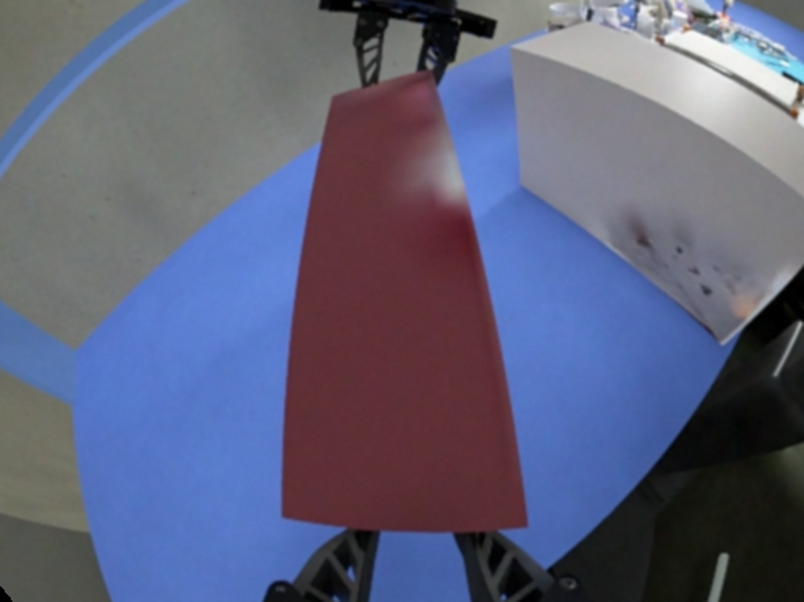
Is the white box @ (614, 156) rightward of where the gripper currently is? yes
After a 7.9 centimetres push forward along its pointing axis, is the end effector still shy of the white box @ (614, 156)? yes
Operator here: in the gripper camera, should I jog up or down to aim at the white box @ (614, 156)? up
